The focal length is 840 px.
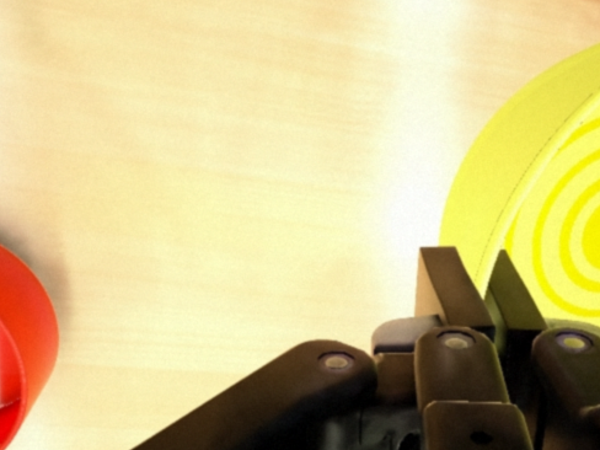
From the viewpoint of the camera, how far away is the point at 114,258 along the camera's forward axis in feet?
0.963

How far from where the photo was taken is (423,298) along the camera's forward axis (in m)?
0.160

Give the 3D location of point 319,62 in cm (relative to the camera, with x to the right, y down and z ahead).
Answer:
(0.6, -5.4, 28.1)

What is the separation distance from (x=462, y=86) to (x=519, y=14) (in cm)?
3.1

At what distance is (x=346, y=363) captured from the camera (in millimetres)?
119

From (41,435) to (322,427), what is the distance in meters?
0.224

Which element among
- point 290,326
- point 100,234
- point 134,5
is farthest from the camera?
point 290,326

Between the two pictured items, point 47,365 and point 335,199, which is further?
point 335,199

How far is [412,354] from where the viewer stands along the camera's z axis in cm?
13.1

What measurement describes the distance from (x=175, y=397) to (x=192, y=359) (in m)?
0.017

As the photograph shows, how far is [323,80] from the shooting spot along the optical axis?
11.18 inches

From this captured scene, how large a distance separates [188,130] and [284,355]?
0.565 feet

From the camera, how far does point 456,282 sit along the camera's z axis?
0.150m

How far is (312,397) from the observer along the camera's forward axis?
0.111 metres

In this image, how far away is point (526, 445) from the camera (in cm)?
9.5

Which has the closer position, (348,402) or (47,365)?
(348,402)

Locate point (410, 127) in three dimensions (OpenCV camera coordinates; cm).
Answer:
(3.9, -3.4, 29.6)

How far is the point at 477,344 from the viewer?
0.123 metres

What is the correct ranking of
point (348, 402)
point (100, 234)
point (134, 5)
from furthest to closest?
point (100, 234) → point (134, 5) → point (348, 402)

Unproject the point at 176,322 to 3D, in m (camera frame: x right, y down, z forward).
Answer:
(-0.045, 0.036, 0.307)

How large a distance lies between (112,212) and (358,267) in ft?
0.300

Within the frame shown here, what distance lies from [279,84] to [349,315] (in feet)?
0.308

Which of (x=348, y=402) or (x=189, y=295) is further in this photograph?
(x=189, y=295)
